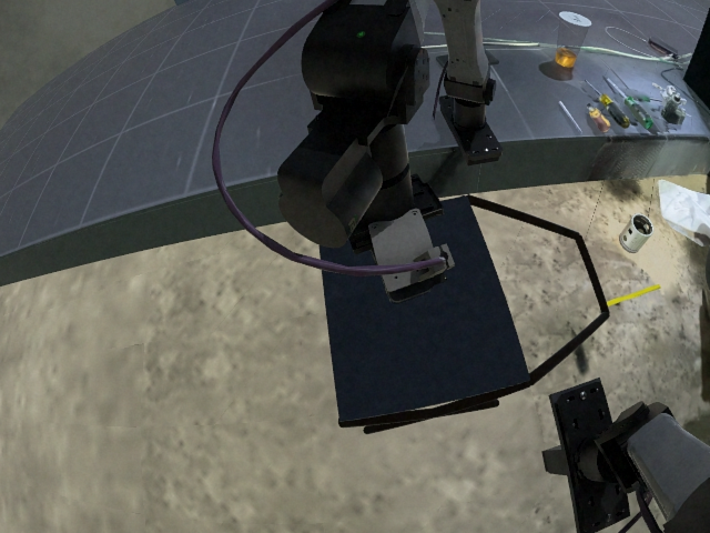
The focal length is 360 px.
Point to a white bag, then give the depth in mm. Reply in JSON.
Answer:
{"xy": [688, 213], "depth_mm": 603}

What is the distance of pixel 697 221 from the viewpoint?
0.587 meters

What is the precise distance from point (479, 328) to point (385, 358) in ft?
0.396

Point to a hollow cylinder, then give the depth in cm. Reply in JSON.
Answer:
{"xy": [634, 243], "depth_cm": 60.6}

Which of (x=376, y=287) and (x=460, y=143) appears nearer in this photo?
(x=376, y=287)

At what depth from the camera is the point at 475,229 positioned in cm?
48.3

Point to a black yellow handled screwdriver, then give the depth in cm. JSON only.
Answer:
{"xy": [605, 100], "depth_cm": 64.2}

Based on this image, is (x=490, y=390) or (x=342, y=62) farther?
(x=490, y=390)

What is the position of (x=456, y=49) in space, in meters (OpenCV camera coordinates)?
(0.147, -0.315, 0.442)

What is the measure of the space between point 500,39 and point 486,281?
0.827 metres

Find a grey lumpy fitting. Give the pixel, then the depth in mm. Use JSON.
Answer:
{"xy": [676, 117], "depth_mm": 587}

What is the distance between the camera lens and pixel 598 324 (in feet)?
1.547

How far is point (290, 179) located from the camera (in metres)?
0.222

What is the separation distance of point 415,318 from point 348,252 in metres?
0.134

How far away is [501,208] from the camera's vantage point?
1.692 feet

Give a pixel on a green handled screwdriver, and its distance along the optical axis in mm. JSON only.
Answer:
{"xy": [646, 120], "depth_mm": 588}

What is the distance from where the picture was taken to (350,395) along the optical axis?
405 millimetres

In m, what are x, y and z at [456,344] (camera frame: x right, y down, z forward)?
(0.122, 0.094, 0.411)

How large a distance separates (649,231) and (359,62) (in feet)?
2.420

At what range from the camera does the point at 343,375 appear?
0.418m

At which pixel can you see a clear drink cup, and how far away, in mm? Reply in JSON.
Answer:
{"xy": [572, 24], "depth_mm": 631}

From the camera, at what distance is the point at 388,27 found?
0.197 meters

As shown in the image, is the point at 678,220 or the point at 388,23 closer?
the point at 388,23
